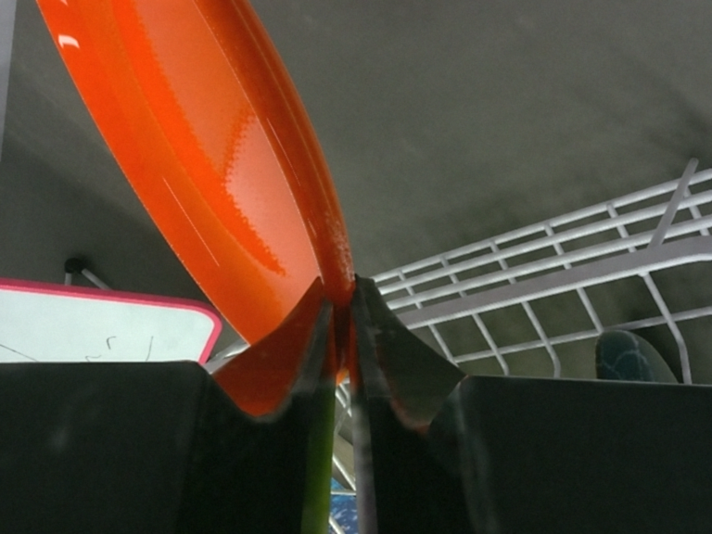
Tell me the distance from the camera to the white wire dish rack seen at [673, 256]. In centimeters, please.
17.8 cm
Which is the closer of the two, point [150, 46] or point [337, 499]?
Point [150, 46]
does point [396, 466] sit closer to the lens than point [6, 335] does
Yes
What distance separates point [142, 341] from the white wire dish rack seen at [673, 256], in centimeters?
37.8 cm
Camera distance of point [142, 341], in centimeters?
46.7 cm
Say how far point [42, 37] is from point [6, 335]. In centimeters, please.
19.8 cm
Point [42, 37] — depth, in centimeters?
42.9 cm
